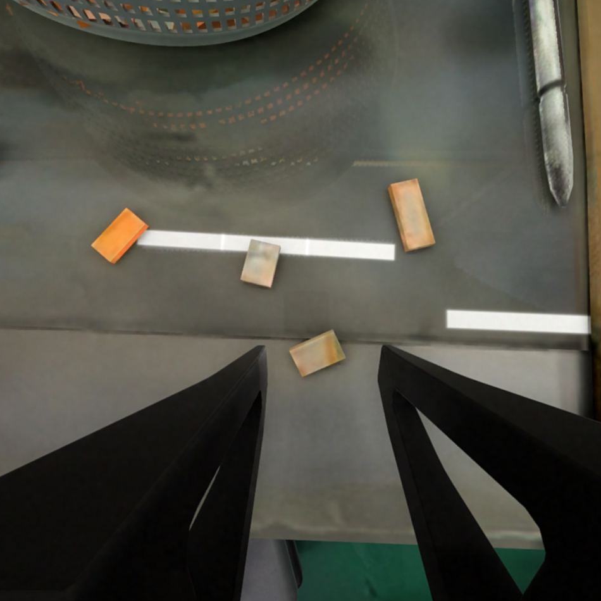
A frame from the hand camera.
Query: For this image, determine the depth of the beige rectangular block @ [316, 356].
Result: about 0.116 m
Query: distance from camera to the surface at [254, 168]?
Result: about 0.125 m
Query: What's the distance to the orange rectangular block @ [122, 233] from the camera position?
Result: about 0.119 m
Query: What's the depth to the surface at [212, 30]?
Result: about 0.107 m
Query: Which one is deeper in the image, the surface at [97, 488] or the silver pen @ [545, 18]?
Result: the silver pen @ [545, 18]
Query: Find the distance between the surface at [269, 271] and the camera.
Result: about 0.117 m
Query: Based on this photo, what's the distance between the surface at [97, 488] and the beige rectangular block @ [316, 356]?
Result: about 0.093 m
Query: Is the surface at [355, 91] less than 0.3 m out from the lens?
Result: yes
